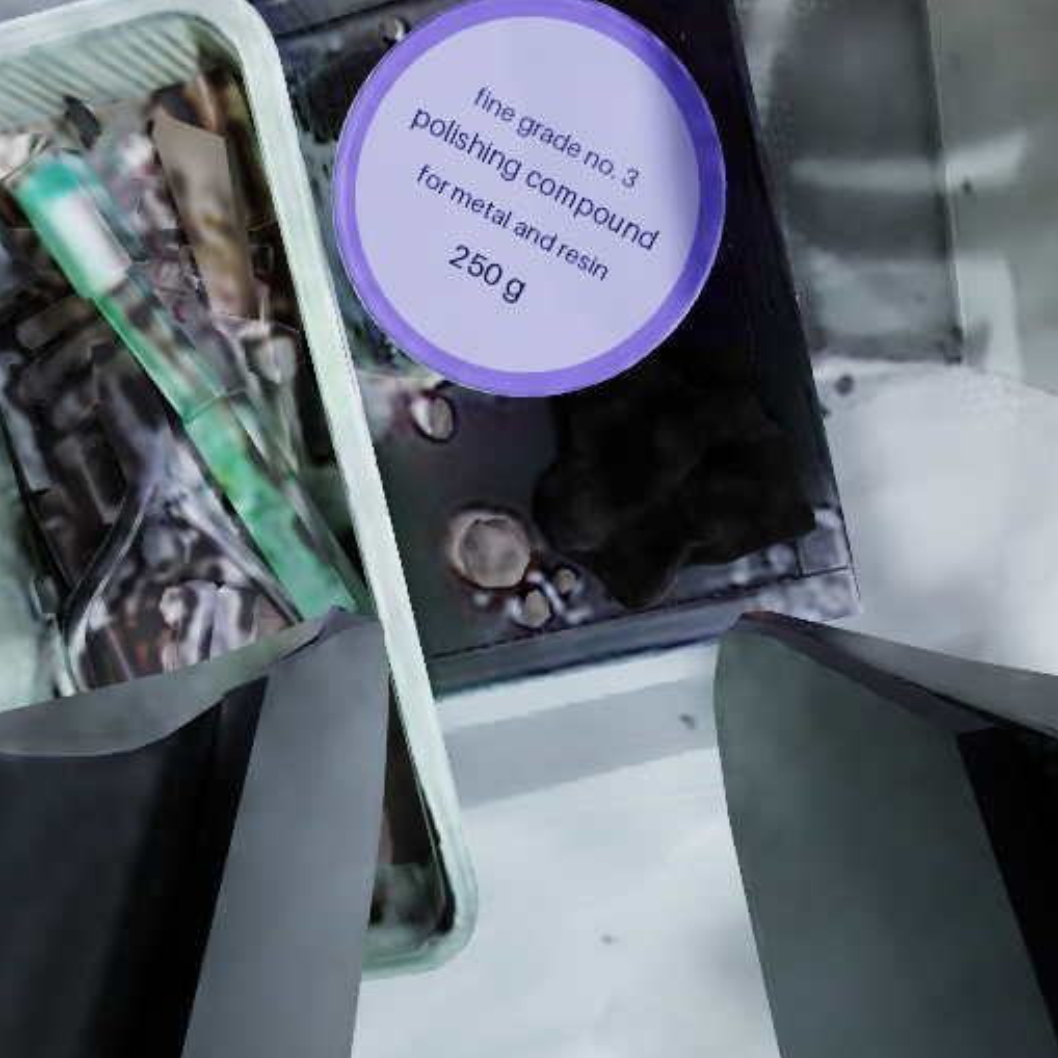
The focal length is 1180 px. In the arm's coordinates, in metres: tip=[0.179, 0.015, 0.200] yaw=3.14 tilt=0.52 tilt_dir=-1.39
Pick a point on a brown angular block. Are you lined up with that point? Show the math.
Brown angular block: pixel (210, 206)
Where the gripper would land: (593, 383)
Error right in the image ≈ -0.108 m
Error up in the image ≈ 0.045 m
Image right, in the arm's axes = (cos(yaw), sin(yaw)) = (cos(3.14), sin(3.14)) = (-1.000, 0.002)
Image up, in the arm's axes = (-sin(yaw), cos(yaw)) = (-0.002, -1.000)
Move = error right × image right + error up × image up = -0.108 × (-1.000, 0.002) + 0.045 × (-0.002, -1.000) = (0.108, -0.045) m
New position = tip + move = (0.179, 0.015) + (0.108, -0.045) = (0.287, -0.030) m
Length of the move = √(0.108² + (-0.045)²) = 0.117 m
Lined up (within 0.02 m)? 0.117 ≥ 0.02, so no
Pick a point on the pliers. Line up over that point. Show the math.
Pliers: pixel (119, 389)
Where the gripper would land: (593, 383)
Error right in the image ≈ -0.138 m
Error up in the image ≈ -0.007 m
Image right, in the arm's axes = (cos(yaw), sin(yaw)) = (cos(3.14), sin(3.14)) = (-1.000, 0.002)
Image up, in the arm's axes = (-sin(yaw), cos(yaw)) = (-0.002, -1.000)
Move = error right × image right + error up × image up = -0.138 × (-1.000, 0.002) + (-0.007) × (-0.002, -1.000) = (0.138, 0.007) m
New position = tip + move = (0.179, 0.015) + (0.138, 0.007) = (0.317, 0.022) m
Length of the move = √(0.138² + 0.007²) = 0.138 m
Lined up before moving (within 0.02 m)? 0.138 ≥ 0.02, so no
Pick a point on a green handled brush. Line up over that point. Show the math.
Green handled brush: pixel (310, 576)
Where the gripper would land: (593, 383)
Error right in the image ≈ -0.081 m
Error up in the image ≈ -0.060 m
Image right, in the arm's axes = (cos(yaw), sin(yaw)) = (cos(3.14), sin(3.14)) = (-1.000, 0.002)
Image up, in the arm's axes = (-sin(yaw), cos(yaw)) = (-0.002, -1.000)
Move = error right × image right + error up × image up = -0.081 × (-1.000, 0.002) + (-0.060) × (-0.002, -1.000) = (0.081, 0.060) m
New position = tip + move = (0.179, 0.015) + (0.081, 0.060) = (0.260, 0.075) m
Length of the move = √(0.081² + 0.060²) = 0.101 m
Lined up before moving (within 0.02 m)? 0.101 ≥ 0.02, so no
